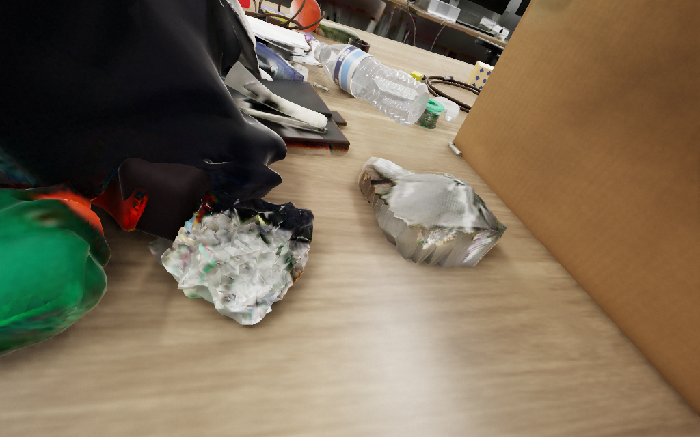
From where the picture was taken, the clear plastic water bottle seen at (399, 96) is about 411 millimetres away.
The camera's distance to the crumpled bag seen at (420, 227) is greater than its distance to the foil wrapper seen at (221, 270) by 63 millimetres.
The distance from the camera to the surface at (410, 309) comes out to 206 millimetres.
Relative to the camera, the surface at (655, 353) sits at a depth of 232 millimetres.
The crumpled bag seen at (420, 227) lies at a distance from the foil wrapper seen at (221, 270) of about 134 millimetres.
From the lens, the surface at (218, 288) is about 158 millimetres away.
